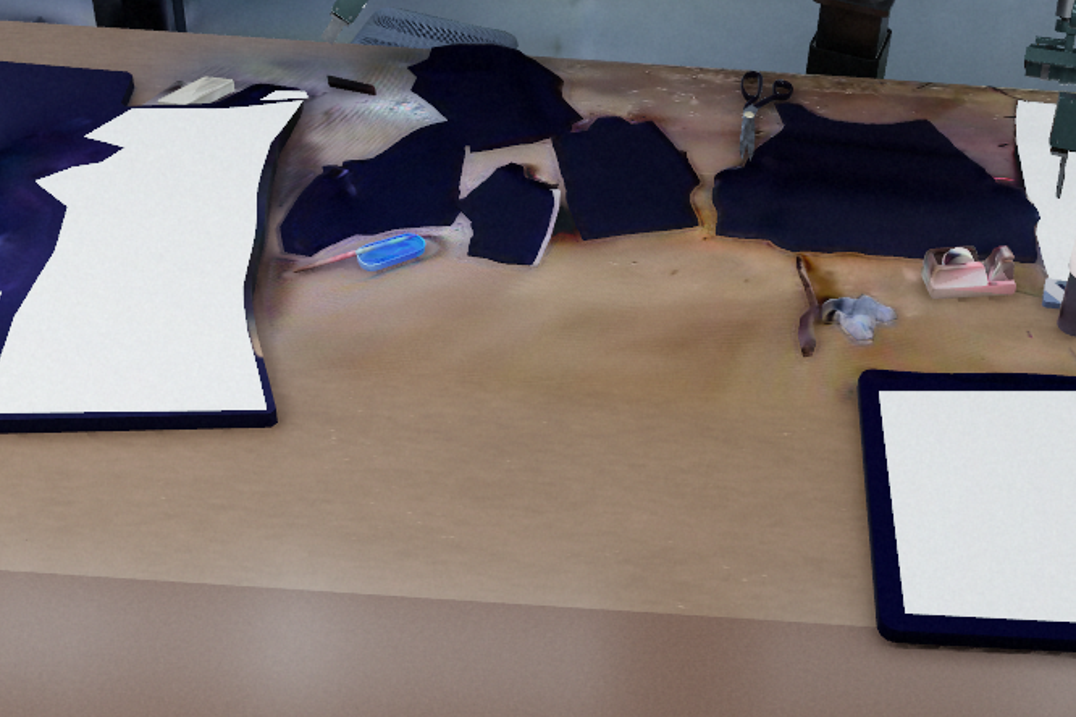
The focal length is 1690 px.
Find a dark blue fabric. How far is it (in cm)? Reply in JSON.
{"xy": [810, 175], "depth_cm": 295.7}
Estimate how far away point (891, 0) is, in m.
3.22
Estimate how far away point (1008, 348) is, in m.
2.63
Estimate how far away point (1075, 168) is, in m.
3.02
